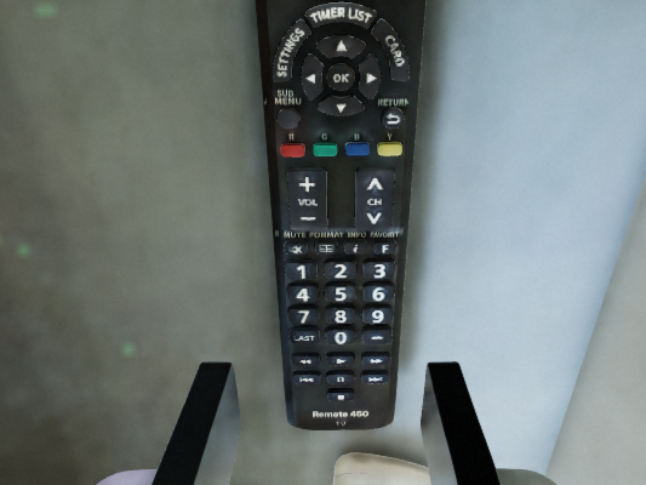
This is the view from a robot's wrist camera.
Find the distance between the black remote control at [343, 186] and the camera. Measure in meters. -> 0.166m.
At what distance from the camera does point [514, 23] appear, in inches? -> 6.4in.
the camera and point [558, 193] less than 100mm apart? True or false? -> False.
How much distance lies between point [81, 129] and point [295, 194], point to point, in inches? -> 3.4in.
